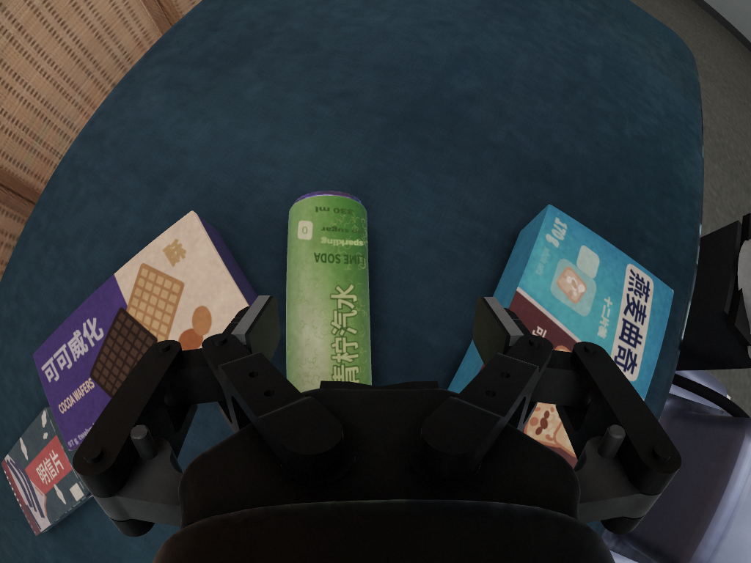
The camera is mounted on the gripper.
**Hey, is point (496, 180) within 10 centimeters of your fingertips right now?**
no

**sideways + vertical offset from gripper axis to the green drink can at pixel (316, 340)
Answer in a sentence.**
In the wrist camera view, aligning the jaws with the green drink can takes a move of 3.5 centimeters left and 3.8 centimeters down.

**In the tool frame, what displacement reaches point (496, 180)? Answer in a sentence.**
It's 10.5 centimeters right, 4.8 centimeters up and 16.0 centimeters forward in the gripper's frame.

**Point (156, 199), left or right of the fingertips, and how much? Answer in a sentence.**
To line the gripper up with point (156, 199), it needs to move 20.7 centimeters left.

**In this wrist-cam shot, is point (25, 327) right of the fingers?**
no

